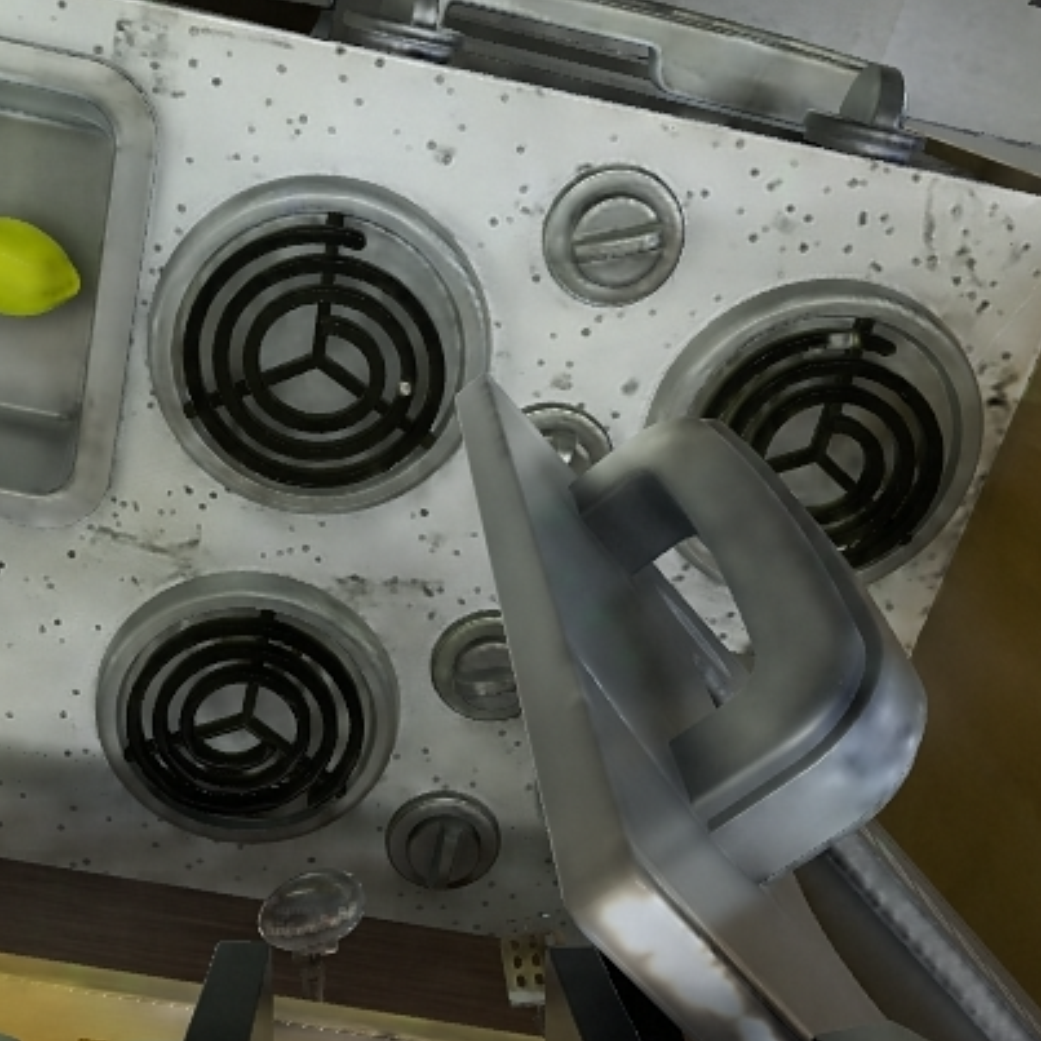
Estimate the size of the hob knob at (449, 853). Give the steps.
Physical size ≈ 3.6 cm
Edge pixels: (418, 822), (469, 874)
Size in pixels = √((469 - 418)² + (874 - 822)²) = 73 px
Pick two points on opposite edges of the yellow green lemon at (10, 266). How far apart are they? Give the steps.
Physical size ≈ 3.8 cm
Edge pixels: (10, 220), (10, 314)
Size in pixels = 314 - 220 = 94 px
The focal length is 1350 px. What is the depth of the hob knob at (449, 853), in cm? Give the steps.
Distance from the camera = focal length × physical size / size in pixels = 1350 × 3.6 / 73 = 66.6 cm
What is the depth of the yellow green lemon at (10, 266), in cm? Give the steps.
Distance from the camera = focal length × physical size / size in pixels = 1350 × 3.8 / 94 = 54.6 cm
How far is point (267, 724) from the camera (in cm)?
60.3
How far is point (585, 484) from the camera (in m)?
0.27
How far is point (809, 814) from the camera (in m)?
0.17
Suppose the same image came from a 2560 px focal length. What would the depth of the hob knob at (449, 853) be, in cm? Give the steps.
Distance from the camera = focal length × physical size / size in pixels = 2560 × 3.6 / 73 = 126.2 cm
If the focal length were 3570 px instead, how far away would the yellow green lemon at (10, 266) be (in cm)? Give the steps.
Distance from the camera = focal length × physical size / size in pixels = 3570 × 3.8 / 94 = 144.3 cm
